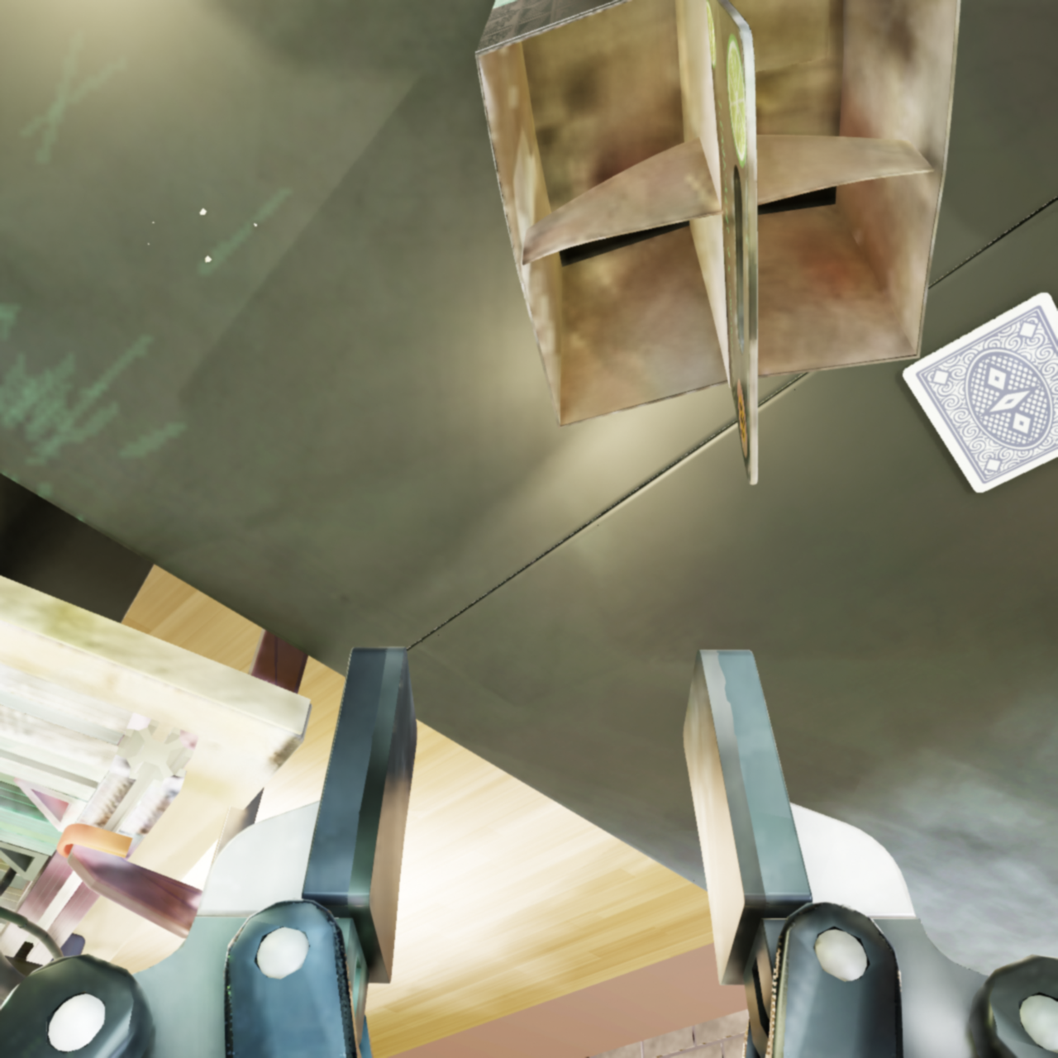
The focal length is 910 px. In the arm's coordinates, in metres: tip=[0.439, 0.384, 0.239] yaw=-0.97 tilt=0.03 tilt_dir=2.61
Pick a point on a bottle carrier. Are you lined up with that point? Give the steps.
Bottle carrier: at (655, 130)
Spot straight below the gripper: (555, 112)
Offset right in the picture ≈ 0.037 m
Offset up in the picture ≈ -0.006 m
Picture right, in the arm's axes = (cos(yaw), sin(yaw)) = (cos(-0.97), sin(-0.97)) = (0.565, -0.825)
Picture up, in the arm's axes = (-sin(yaw), cos(yaw)) = (0.825, 0.565)
Move = offset right × picture right + offset up × picture up = 0.037 × (0.565, -0.825) + (-0.006) × (0.825, 0.565) = (0.016, -0.034) m
New position = tip + move = (0.439, 0.384) + (0.016, -0.034) = (0.455, 0.350) m
Distance to move = √(0.016² + (-0.034)²) = 0.038 m
Lined up (within 0.02 m)? 0.038 ≥ 0.02, so no
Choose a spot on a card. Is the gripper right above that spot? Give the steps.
Card: at (987, 393)
Spot straight below the gripper: (555, 112)
Offset right in the picture ≈ 0.194 m
Offset up in the picture ≈ -0.118 m
Picture right, in the arm's axes = (cos(yaw), sin(yaw)) = (cos(-0.97), sin(-0.97)) = (0.565, -0.825)
Picture up, in the arm's axes = (-sin(yaw), cos(yaw)) = (0.825, 0.565)
Move = offset right × picture right + offset up × picture up = 0.194 × (0.565, -0.825) + (-0.118) × (0.825, 0.565) = (0.012, -0.227) m
New position = tip + move = (0.439, 0.384) + (0.012, -0.227) = (0.451, 0.157) m
Distance to move = √(0.012² + (-0.227)²) = 0.227 m
Lined up (within 0.02 m)? 0.227 ≥ 0.02, so no
